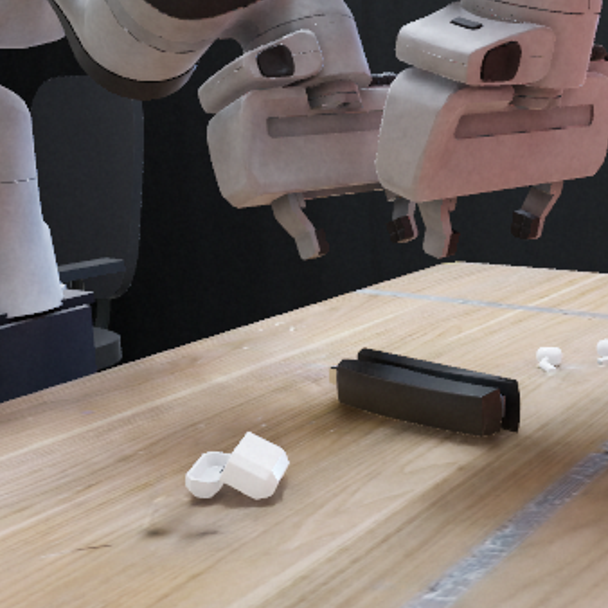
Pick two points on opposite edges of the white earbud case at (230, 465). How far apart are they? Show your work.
Real size ≈ 5.8 cm
Edge pixels: (196, 464), (287, 467)
Size in the image = sqrt((287 - 196)^2 + (467 - 464)^2) = 91 px
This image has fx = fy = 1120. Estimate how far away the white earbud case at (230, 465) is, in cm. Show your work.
Distance = focal length * real size / size in the image = 1120 * 5.8 / 91 = 71.4 cm
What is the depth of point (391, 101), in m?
0.680
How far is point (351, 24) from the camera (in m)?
0.836
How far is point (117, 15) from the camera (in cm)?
79.3
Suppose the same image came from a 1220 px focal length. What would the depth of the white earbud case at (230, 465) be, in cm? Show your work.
Distance = focal length * real size / size in the image = 1220 * 5.8 / 91 = 77.8 cm
